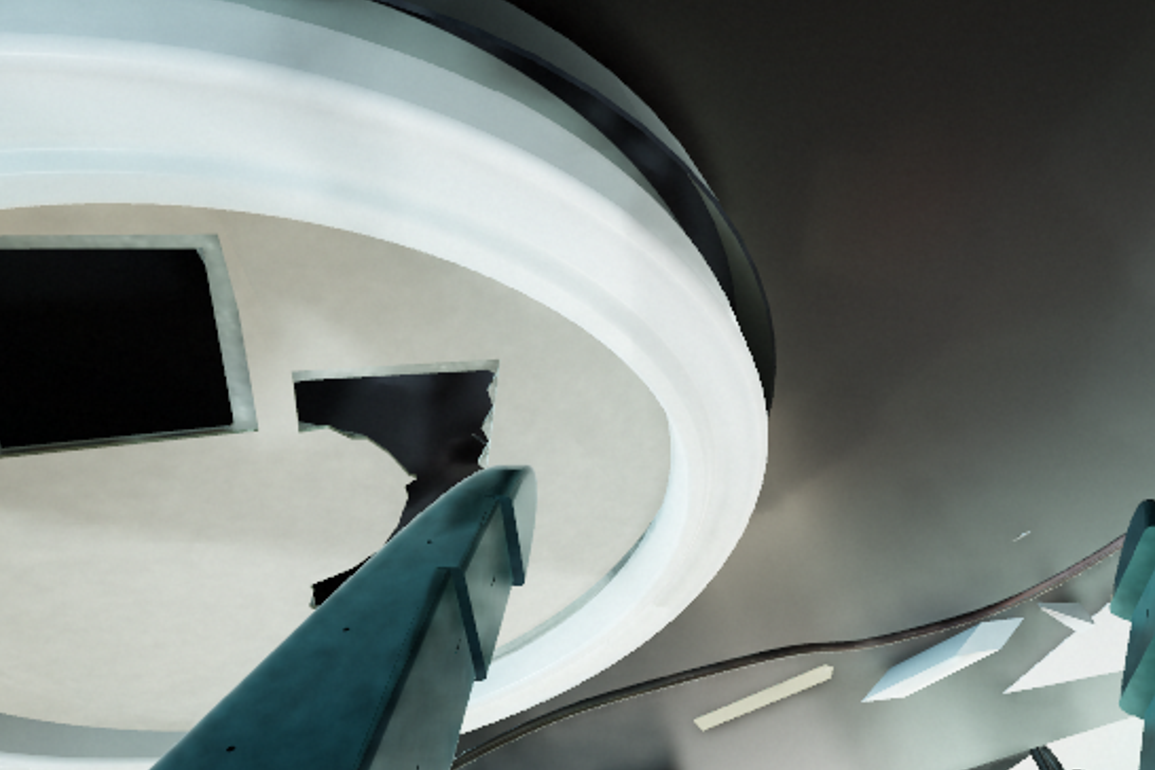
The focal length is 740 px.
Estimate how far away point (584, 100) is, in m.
0.11
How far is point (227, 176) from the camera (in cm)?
7.6
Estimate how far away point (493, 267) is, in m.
0.09
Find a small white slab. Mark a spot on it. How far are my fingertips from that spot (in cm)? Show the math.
Where the fingertips would meet: pixel (662, 463), depth ≈ 8.0 cm
Small white slab: pixel (891, 684), depth ≈ 34.3 cm
Ahead = object depth − fingertip depth = 34.3 − 8.0 = 26.3 cm
Right of the fingertips ≈ 10.4 cm
Down from the fingertips ≈ 12.4 cm
Straight-line distance = √(ahead² + right² + down²) = √(26.3² + 10.4² + 12.4²) = 30.9 cm
